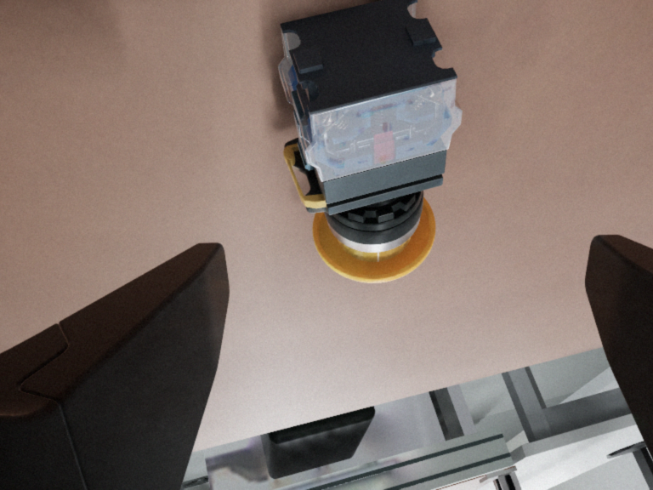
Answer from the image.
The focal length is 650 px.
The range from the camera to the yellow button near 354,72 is one hundred thirty-nine millimetres.
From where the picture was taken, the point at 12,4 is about one hundred thirty millimetres away.
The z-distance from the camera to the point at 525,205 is two hundred sixty-six millimetres.
